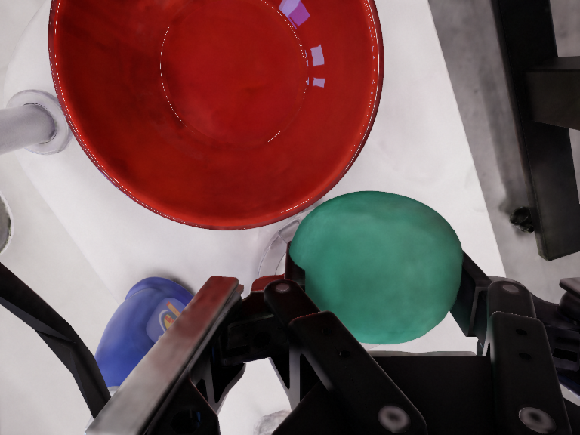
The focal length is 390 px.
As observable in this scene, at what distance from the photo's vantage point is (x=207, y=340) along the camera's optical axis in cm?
9.7

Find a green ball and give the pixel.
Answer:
[379,250]

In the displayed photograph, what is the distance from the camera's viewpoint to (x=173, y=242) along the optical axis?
0.301 metres

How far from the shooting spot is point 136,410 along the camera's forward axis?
0.238 ft

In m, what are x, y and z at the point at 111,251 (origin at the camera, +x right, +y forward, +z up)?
(-0.141, 0.304, -0.027)

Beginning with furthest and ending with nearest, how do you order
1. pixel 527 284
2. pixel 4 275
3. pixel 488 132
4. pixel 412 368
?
pixel 527 284 → pixel 488 132 → pixel 412 368 → pixel 4 275

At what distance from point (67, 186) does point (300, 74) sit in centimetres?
19.0

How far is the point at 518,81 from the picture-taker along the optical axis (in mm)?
586

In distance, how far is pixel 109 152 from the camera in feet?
0.672

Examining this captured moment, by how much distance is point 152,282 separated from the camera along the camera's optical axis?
0.956 feet

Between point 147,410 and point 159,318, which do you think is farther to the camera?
point 159,318

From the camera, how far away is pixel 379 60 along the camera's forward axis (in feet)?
0.590

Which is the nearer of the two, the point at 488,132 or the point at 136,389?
the point at 136,389

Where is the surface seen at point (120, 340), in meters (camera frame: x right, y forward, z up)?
(-0.104, 0.238, -0.076)

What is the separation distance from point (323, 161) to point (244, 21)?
0.093 meters

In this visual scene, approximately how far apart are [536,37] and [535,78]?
0.220ft

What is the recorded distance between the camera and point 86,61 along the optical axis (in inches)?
7.72

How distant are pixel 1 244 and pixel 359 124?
0.862 m
